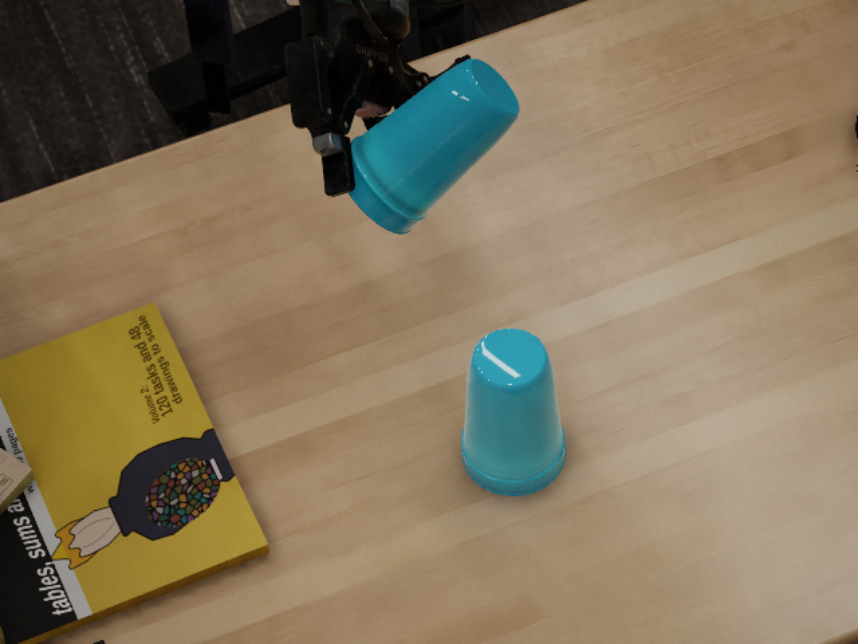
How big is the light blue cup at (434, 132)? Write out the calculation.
Real size ≈ 13.0 cm
Edges: (360, 207), (496, 71)
Size in the image = √((496 - 360)² + (207 - 71)²) = 192 px
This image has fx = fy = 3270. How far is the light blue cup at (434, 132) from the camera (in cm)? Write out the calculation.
Distance from the camera = focal length × real size / size in the image = 3270 × 13.0 / 192 = 221.4 cm
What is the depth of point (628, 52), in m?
2.518
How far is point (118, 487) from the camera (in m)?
2.293
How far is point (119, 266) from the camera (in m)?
2.420
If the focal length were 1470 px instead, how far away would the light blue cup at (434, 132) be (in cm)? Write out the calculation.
Distance from the camera = focal length × real size / size in the image = 1470 × 13.0 / 192 = 99.5 cm
